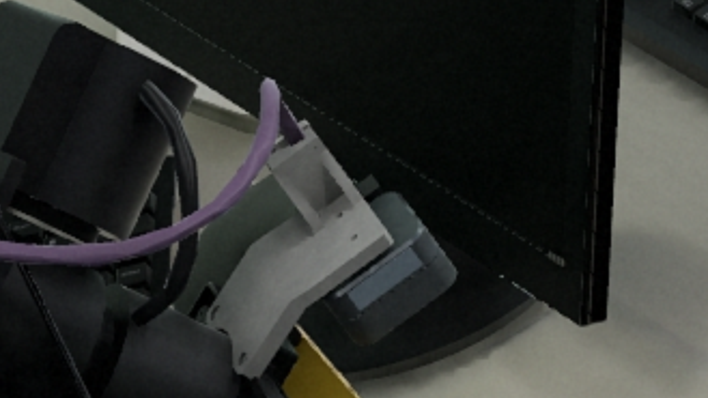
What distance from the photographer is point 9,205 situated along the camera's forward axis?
158.5cm

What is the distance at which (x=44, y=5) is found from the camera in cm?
247.5

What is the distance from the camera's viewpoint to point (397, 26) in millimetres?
2006

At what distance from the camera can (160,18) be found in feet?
7.182

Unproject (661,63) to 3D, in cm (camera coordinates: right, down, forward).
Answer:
(14.2, -6.3, 224.4)

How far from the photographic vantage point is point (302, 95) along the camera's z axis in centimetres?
208.6

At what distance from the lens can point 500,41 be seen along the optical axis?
1938mm

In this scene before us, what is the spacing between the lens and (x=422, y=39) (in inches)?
78.35

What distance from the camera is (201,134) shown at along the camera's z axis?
231.6cm

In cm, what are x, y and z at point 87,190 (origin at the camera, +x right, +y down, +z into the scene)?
(-8.7, -0.3, 158.6)

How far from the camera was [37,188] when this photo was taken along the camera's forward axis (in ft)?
5.193
